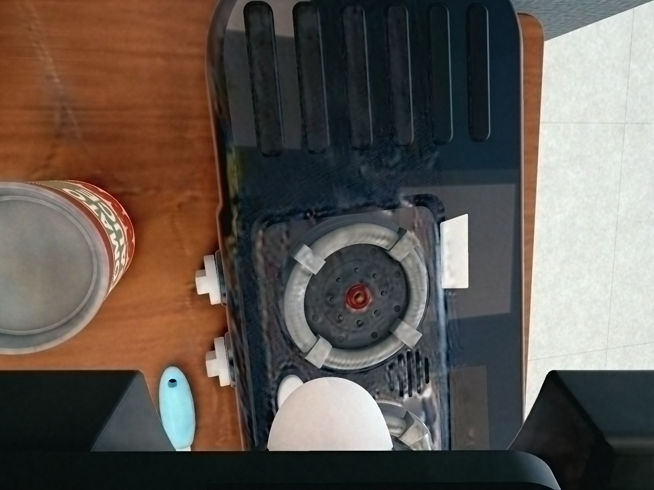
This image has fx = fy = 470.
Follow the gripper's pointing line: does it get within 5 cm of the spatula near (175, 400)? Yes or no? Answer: no
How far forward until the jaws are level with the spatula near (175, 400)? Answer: 9.6 cm
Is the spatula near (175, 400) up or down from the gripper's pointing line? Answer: down
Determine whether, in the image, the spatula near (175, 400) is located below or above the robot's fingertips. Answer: above
